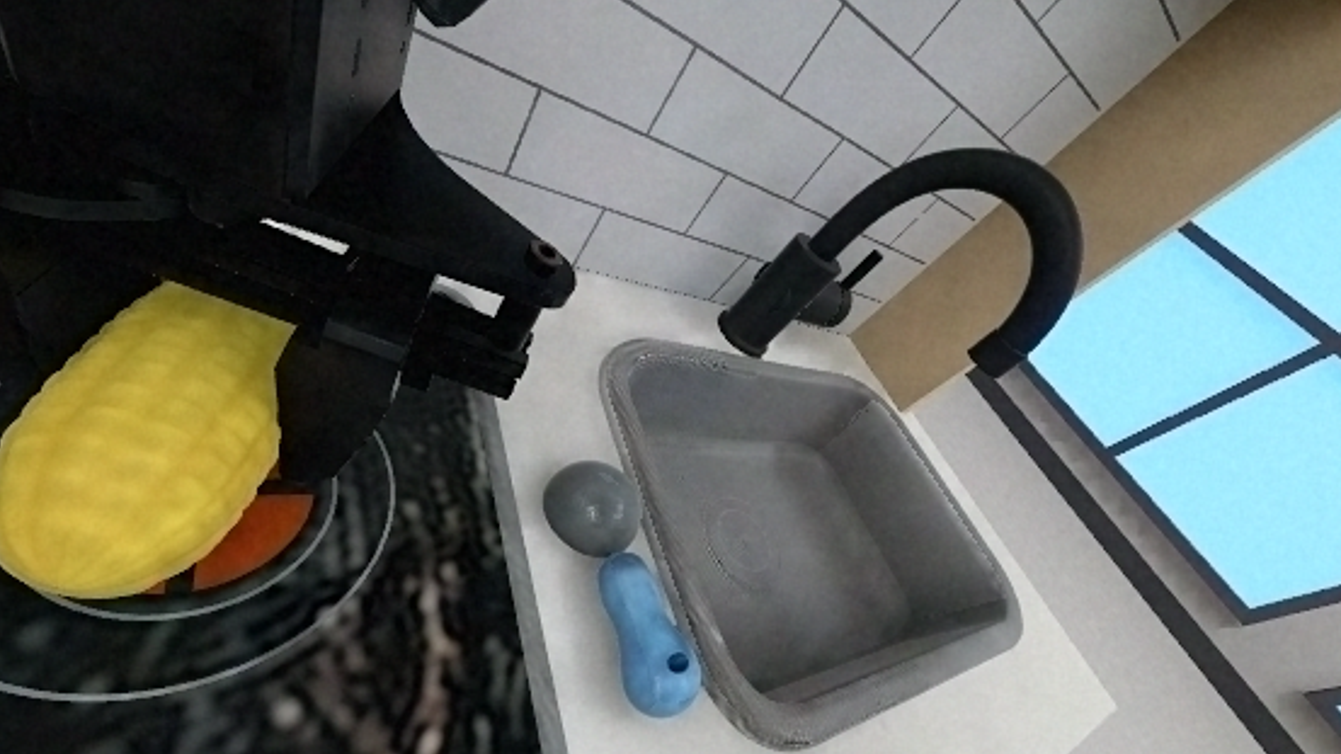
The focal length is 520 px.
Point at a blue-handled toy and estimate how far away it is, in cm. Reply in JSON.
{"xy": [638, 619], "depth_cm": 14.9}
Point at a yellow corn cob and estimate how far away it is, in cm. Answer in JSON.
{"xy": [112, 505], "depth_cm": 7.0}
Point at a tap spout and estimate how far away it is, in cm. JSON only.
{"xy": [1056, 214], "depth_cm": 20.5}
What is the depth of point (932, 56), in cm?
23.0
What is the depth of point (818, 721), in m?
0.172
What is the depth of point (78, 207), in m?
0.060
